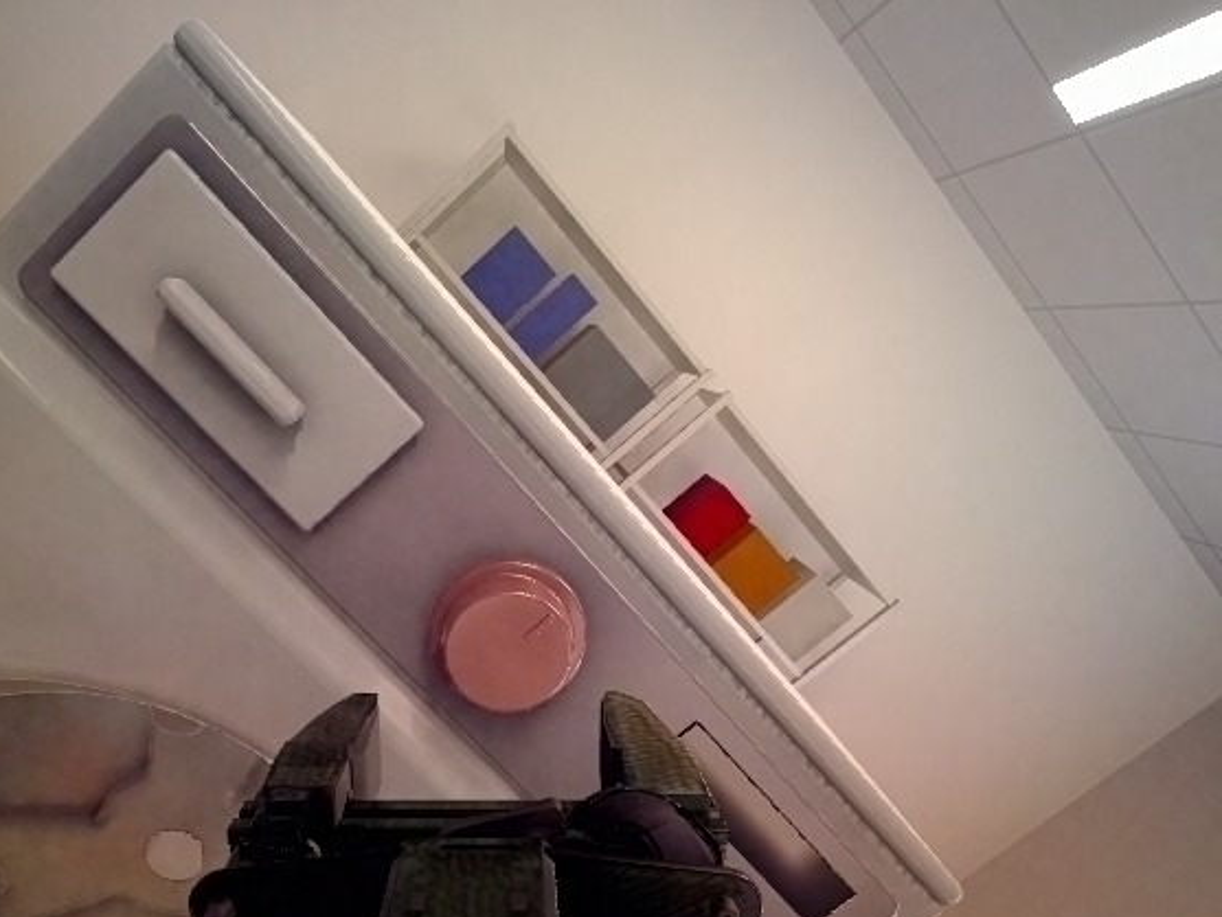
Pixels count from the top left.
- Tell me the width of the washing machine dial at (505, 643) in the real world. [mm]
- It's about 46 millimeters across.
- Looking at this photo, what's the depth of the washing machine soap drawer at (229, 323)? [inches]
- Estimated at 8.8 inches.
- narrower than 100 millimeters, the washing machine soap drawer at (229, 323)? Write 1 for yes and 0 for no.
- 1
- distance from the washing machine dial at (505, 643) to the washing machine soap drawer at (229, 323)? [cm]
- That's roughly 12.1 centimeters.
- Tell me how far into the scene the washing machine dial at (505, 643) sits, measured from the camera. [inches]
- Approximately 9.1 inches.
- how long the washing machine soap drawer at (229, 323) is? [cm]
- 10.0 centimeters, roughly.
